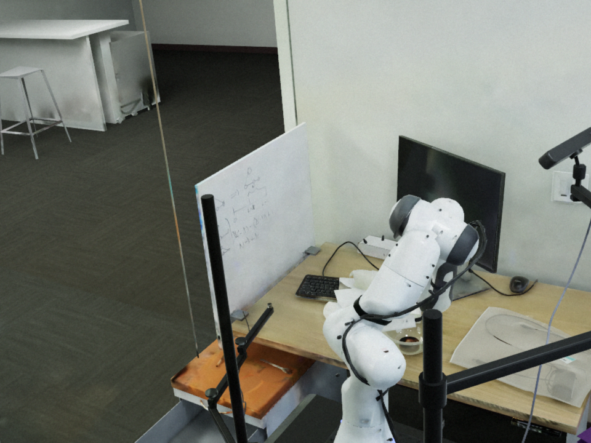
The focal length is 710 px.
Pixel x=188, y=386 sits 2.49 m from the camera.
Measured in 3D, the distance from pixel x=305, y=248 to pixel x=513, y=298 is 0.88 m.
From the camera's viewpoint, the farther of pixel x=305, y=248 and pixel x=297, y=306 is pixel x=305, y=248.
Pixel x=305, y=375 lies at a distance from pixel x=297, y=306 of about 0.25 m.
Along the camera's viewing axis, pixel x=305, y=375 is 2.57 m out.
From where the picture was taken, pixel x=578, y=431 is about 2.47 m away.
